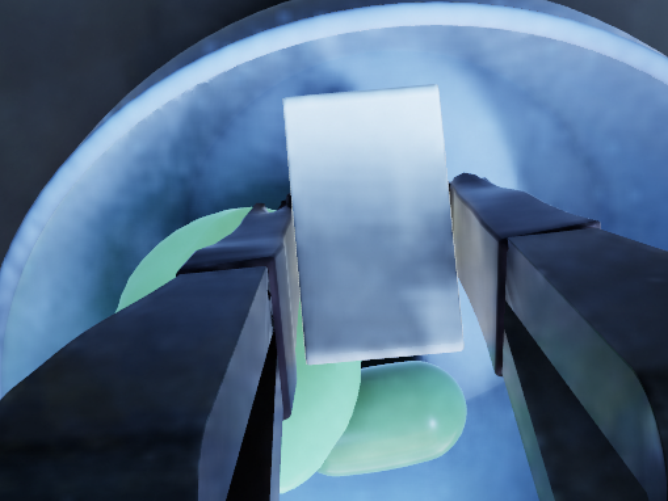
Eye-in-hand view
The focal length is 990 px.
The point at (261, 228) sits 13.7 centimeters from the camera.
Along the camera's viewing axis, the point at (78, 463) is 7.7 centimeters out.
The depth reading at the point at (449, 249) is 13.2 centimeters.
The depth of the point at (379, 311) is 13.1 centimeters.
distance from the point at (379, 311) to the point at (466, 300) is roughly 6.2 centimeters
